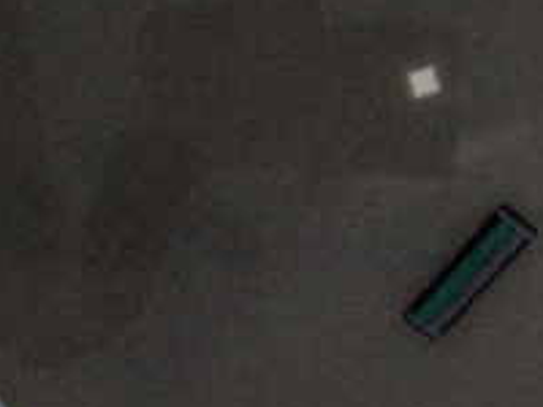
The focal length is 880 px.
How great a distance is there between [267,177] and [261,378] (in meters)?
0.056

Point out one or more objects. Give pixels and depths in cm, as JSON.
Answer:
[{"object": "blade cartridge", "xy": [460, 283], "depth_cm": 21.9}]

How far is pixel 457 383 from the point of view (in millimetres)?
232

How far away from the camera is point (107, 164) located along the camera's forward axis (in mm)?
217

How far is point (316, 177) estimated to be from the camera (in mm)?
216

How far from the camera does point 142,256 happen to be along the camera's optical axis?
0.224m

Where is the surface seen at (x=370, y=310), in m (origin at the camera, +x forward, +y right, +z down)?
(0.226, 0.026, 0.028)

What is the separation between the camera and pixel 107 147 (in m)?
0.215

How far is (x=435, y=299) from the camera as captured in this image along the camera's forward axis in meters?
0.220

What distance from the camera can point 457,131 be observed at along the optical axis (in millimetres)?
211

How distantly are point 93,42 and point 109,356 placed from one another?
8.1 centimetres

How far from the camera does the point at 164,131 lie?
214 mm

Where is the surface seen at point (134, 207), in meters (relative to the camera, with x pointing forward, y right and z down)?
(0.220, -0.034, 0.001)

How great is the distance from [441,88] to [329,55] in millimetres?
27
